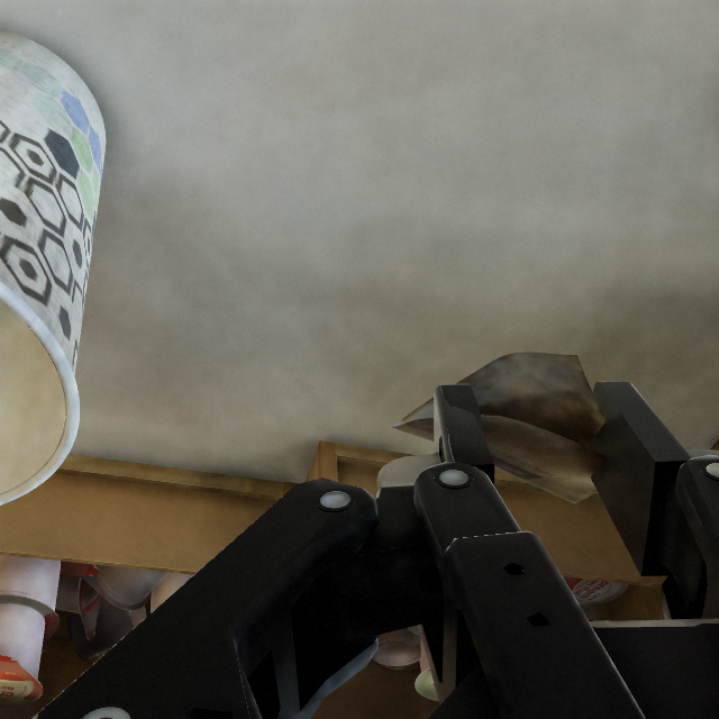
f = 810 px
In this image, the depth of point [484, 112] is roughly 25.4 centimetres.
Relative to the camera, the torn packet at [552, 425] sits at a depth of 17.6 centimetres.
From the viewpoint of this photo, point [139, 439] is 34.8 centimetres away.
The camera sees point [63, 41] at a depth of 23.3 centimetres.
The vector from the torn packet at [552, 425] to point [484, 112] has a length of 12.0 centimetres.
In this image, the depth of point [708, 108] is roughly 25.6 centimetres.
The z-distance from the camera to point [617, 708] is 7.4 centimetres.
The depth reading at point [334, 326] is 31.0 centimetres.
